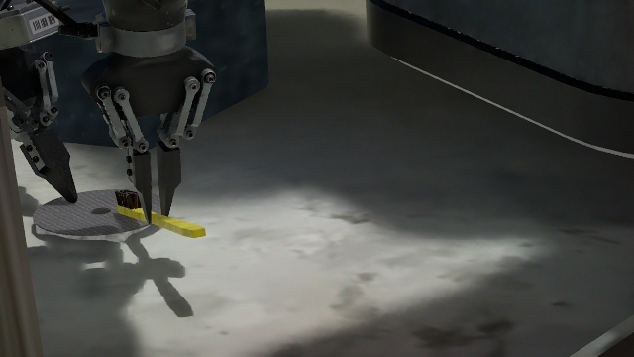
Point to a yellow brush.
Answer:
(194, 232)

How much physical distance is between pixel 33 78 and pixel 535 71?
39.5 cm

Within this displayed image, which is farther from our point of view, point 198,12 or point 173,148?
point 198,12

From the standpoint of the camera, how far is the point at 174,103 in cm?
147.0

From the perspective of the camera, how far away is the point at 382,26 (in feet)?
5.962

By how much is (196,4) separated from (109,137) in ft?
0.464

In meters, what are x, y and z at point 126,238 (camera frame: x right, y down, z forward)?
(-0.144, 0.045, 1.574)

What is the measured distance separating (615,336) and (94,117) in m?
0.802

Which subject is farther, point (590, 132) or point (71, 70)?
point (71, 70)

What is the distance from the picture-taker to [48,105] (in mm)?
1634

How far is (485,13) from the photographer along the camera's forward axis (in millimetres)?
1659

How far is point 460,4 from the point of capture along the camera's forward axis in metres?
1.694

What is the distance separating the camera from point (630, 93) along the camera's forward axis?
1523 mm

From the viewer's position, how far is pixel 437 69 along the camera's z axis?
68.53 inches

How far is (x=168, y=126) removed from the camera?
1496 mm

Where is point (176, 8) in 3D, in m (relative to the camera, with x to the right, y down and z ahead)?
(-0.096, -0.117, 1.429)

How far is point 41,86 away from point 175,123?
20.4cm

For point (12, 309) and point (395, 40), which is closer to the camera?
point (12, 309)
